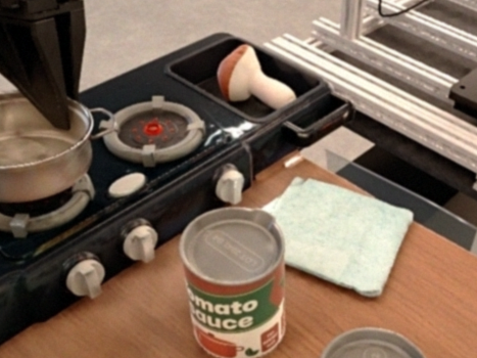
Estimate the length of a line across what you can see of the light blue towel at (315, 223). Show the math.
True span ~ 12.2 cm
Opposite edges: (266, 204), (395, 256)
Span in pixels = sqrt((395 - 266)**2 + (256 - 204)**2) = 139 px
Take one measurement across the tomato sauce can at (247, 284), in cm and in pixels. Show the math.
True span ~ 6.2 cm
Opposite edges: (186, 284), (284, 284)
Span in pixels = 284 - 186 = 98 px
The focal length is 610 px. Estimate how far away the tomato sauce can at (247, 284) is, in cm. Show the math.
Distance from the camera = focal length * true span / span in pixels = 610 * 6.2 / 98 = 38.6 cm
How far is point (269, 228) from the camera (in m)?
0.396
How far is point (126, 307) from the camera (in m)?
0.443
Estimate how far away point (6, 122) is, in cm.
44.1
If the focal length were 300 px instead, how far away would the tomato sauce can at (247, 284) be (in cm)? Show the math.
Distance from the camera = focal length * true span / span in pixels = 300 * 6.2 / 98 = 19.0 cm
